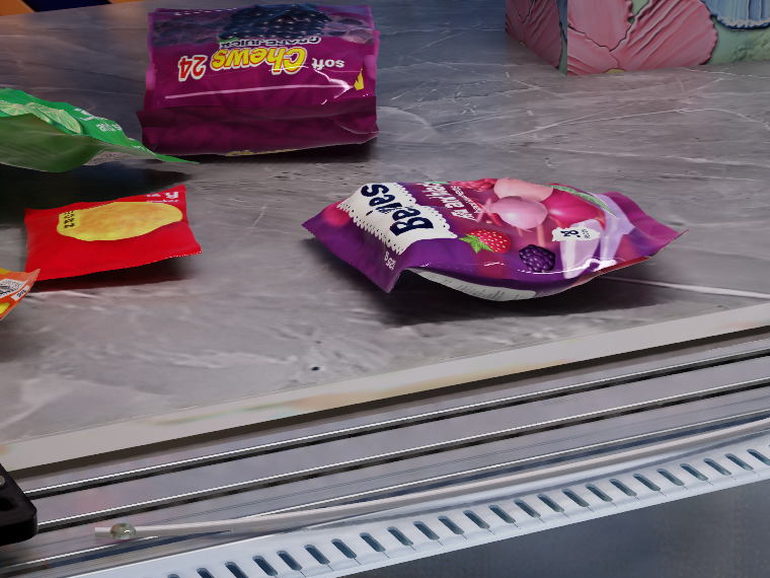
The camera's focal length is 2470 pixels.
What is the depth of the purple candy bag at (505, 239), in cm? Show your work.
True size ~ 17.3 cm
Endpoints: (318, 239), (674, 239)
Size in the image = 674 - 318 = 356 px
Distance = focal length * true size / size in the image = 2470 * 17.3 / 356 = 120.0 cm
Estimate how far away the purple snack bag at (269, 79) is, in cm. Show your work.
True size ~ 12.4 cm
Endpoints: (146, 82), (375, 77)
Size in the image = sqrt((375 - 146)**2 + (82 - 77)**2) = 229 px
Distance = focal length * true size / size in the image = 2470 * 12.4 / 229 = 133.7 cm
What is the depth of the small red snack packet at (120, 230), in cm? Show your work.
True size ~ 7.9 cm
Endpoints: (26, 245), (188, 221)
Size in the image = sqrt((188 - 26)**2 + (245 - 221)**2) = 164 px
Distance = focal length * true size / size in the image = 2470 * 7.9 / 164 = 119.0 cm
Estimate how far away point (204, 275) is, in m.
1.187
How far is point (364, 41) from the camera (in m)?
1.361
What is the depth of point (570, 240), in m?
1.143
